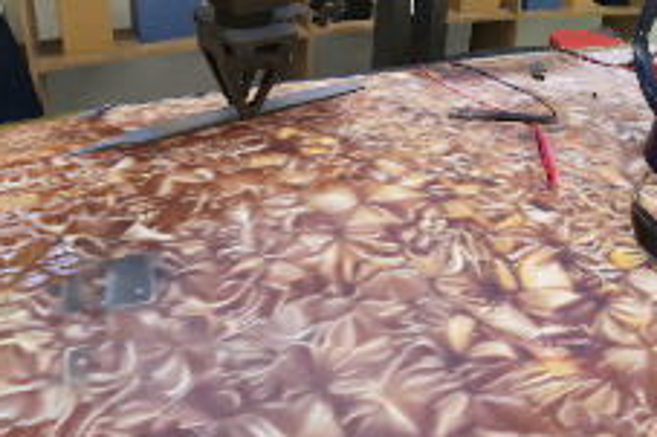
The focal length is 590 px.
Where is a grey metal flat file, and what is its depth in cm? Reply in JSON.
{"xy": [131, 140], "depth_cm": 53.1}
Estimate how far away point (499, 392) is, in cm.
29.9
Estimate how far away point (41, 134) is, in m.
0.586
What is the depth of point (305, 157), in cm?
53.5
